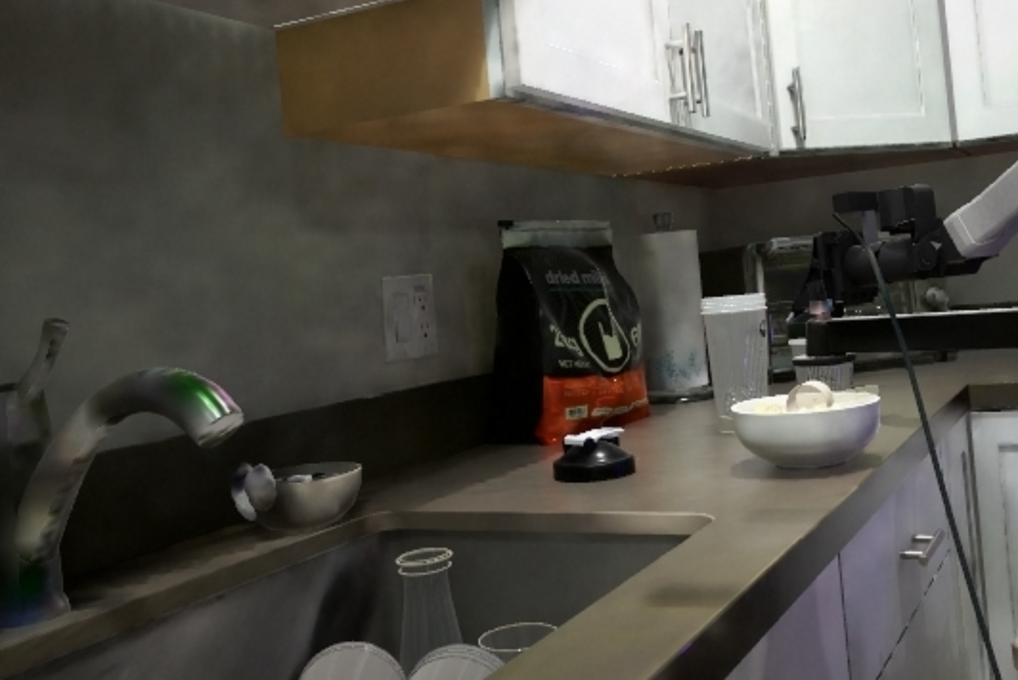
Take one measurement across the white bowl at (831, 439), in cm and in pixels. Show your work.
Real size ~ 15.2 cm
Edge pixels: (735, 432), (877, 432)
Size in pixels = 877 - 735 = 142 px
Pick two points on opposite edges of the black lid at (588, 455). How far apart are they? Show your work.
Real size ~ 8.1 cm
Edge pixels: (563, 455), (632, 455)
Size in pixels = 632 - 563 = 69 px
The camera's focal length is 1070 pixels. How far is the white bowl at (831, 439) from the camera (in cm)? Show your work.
Distance from the camera = focal length * real size / size in pixels = 1070 * 15.2 / 142 = 114.5 cm
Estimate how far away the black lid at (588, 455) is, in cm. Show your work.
Distance from the camera = focal length * real size / size in pixels = 1070 * 8.1 / 69 = 125.6 cm
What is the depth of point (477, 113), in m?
1.258
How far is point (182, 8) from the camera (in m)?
1.164
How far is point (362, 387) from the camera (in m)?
1.378
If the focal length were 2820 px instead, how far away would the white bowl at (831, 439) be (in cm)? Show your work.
Distance from the camera = focal length * real size / size in pixels = 2820 * 15.2 / 142 = 301.9 cm
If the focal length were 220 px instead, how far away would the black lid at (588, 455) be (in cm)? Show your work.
Distance from the camera = focal length * real size / size in pixels = 220 * 8.1 / 69 = 25.8 cm
